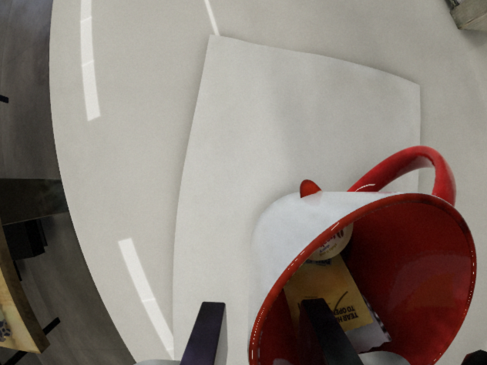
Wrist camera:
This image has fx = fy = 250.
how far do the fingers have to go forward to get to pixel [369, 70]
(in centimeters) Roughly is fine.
Roughly 10 cm
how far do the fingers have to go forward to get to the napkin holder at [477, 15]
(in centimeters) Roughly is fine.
Roughly 8 cm
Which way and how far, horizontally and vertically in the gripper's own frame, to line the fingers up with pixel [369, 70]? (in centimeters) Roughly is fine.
9 cm to the right, 13 cm up
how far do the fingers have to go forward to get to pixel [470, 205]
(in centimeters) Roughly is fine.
Roughly 11 cm
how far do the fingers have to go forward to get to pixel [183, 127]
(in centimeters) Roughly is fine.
Roughly 10 cm
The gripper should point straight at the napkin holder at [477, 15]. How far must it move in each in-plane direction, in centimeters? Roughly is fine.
24 cm to the right, 22 cm up
